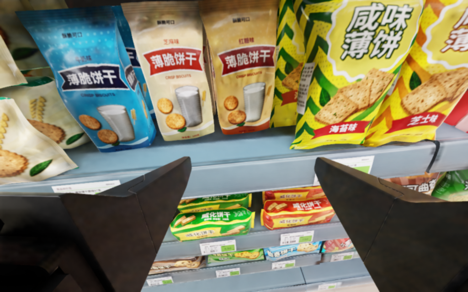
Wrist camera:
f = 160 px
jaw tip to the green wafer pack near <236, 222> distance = 27 centimeters.
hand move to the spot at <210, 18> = Left: 5 centimeters, up: 12 centimeters, forward: 13 centimeters.
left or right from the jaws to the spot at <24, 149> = Left.
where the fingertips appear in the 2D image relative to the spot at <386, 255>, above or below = Above.
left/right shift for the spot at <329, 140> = Right: 10 centimeters.
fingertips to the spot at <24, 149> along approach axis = 5 centimeters.
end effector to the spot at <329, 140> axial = 9 centimeters.
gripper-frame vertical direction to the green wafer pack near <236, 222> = Down.
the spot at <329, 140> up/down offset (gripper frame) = Down: 2 centimeters.
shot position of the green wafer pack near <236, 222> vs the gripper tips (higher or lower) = Lower.
